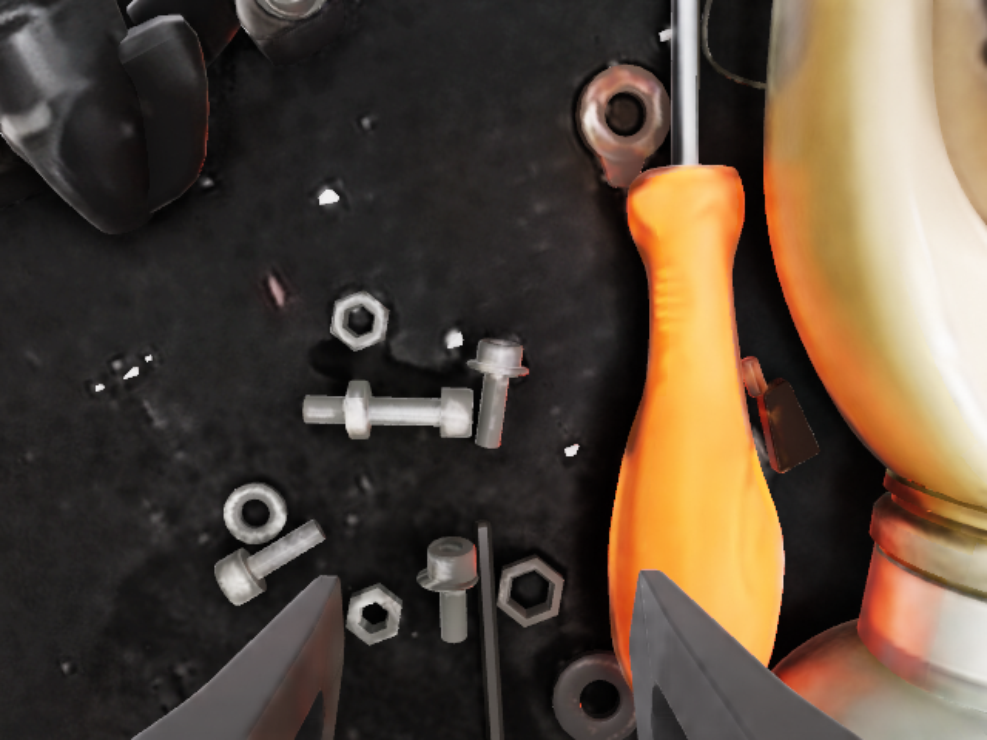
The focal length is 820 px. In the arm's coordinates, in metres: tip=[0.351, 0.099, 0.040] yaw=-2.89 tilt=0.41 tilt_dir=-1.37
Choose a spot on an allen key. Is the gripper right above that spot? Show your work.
Allen key: at (489, 598)
Where the gripper would land: (480, 512)
Error right in the picture ≈ 0.002 m
Error up in the picture ≈ -0.017 m
Picture right, in the arm's axes = (cos(yaw), sin(yaw)) = (cos(-2.89), sin(-2.89)) = (-0.969, -0.249)
Picture up, in the arm's axes = (-sin(yaw), cos(yaw)) = (0.249, -0.969)
Move = error right × picture right + error up × picture up = 0.002 × (-0.969, -0.249) + (-0.017) × (0.249, -0.969) = (-0.006, 0.016) m
New position = tip + move = (0.351, 0.099) + (-0.006, 0.016) = (0.345, 0.115) m
Length of the move = √((-0.006)² + 0.016²) = 0.017 m
Lined up (within 0.02 m)? 0.017 < 0.02, so yes
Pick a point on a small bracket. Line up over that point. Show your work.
Small bracket: at (790, 429)
Where the gripper would land: (480, 512)
Error right in the picture ≈ 0.061 m
Error up in the picture ≈ 0.018 m
Picture right, in the arm's axes = (cos(yaw), sin(yaw)) = (cos(-2.89), sin(-2.89)) = (-0.969, -0.249)
Picture up, in the arm's axes = (-sin(yaw), cos(yaw)) = (0.249, -0.969)
Move = error right × picture right + error up × picture up = 0.061 × (-0.969, -0.249) + 0.018 × (0.249, -0.969) = (-0.055, -0.033) m
New position = tip + move = (0.351, 0.099) + (-0.055, -0.033) = (0.296, 0.066) m
Length of the move = √((-0.055)² + (-0.033)²) = 0.064 m
Already lined up (within 0.02 m)? 0.064 ≥ 0.02, so no
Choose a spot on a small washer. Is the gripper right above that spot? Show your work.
Small washer: at (272, 526)
Where the gripper would land: (480, 512)
Error right in the picture ≈ -0.042 m
Error up in the picture ≈ -0.004 m
Picture right, in the arm's axes = (cos(yaw), sin(yaw)) = (cos(-2.89), sin(-2.89)) = (-0.969, -0.249)
Picture up, in the arm's axes = (-sin(yaw), cos(yaw)) = (0.249, -0.969)
Move = error right × picture right + error up × picture up = -0.042 × (-0.969, -0.249) + (-0.004) × (0.249, -0.969) = (0.040, 0.014) m
New position = tip + move = (0.351, 0.099) + (0.040, 0.014) = (0.391, 0.113) m
Length of the move = √(0.040² + 0.014²) = 0.042 m
Lined up (within 0.02 m)? 0.042 ≥ 0.02, so no
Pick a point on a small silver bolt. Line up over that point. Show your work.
Small silver bolt: at (503, 364)
Where the gripper would land: (480, 512)
Error right in the picture ≈ 0.004 m
Error up in the picture ≈ 0.031 m
Picture right, in the arm's axes = (cos(yaw), sin(yaw)) = (cos(-2.89), sin(-2.89)) = (-0.969, -0.249)
Picture up, in the arm's axes = (-sin(yaw), cos(yaw)) = (0.249, -0.969)
Move = error right × picture right + error up × picture up = 0.004 × (-0.969, -0.249) + 0.031 × (0.249, -0.969) = (0.004, -0.031) m
New position = tip + move = (0.351, 0.099) + (0.004, -0.031) = (0.355, 0.068) m
Length of the move = √(0.004² + (-0.031)²) = 0.031 m
Already lined up (within 0.02 m)? 0.031 ≥ 0.02, so no
